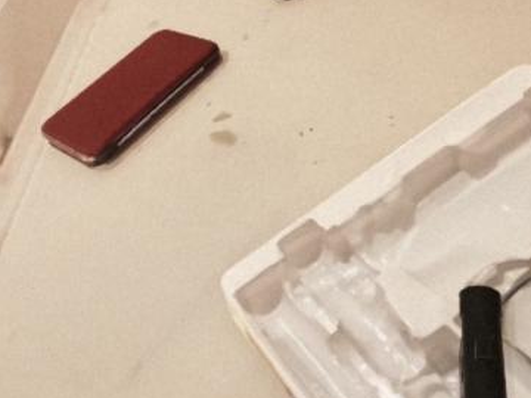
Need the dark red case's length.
15.6cm

